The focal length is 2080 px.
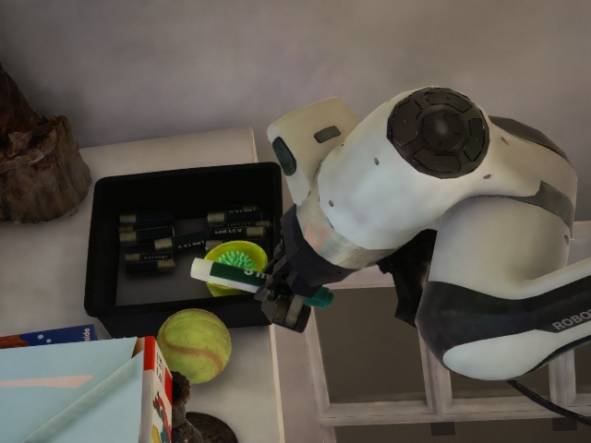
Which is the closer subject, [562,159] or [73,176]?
[562,159]

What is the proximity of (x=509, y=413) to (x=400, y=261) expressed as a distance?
0.65 metres

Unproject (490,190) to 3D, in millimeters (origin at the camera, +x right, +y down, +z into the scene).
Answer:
(137, -22, 1460)

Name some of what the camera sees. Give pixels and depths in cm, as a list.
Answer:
- marker (227,274): 172.6 cm
- thick battery (150,216): 190.9 cm

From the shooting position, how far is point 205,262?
1.73 metres

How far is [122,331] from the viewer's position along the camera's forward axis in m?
1.81

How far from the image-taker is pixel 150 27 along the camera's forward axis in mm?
1915

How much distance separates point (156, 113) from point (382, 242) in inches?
20.79

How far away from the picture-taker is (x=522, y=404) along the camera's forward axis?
217.9cm

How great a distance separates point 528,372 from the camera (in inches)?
57.84

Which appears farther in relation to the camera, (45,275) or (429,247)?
(45,275)

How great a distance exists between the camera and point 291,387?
217.3 cm

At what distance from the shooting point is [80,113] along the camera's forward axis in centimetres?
198.1

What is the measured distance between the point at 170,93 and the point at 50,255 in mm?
195

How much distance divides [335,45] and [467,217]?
0.52 m

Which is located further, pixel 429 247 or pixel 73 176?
pixel 73 176

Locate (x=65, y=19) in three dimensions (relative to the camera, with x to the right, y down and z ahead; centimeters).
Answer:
(-21.1, -18.4, 190.2)

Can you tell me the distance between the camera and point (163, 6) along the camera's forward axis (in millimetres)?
1900
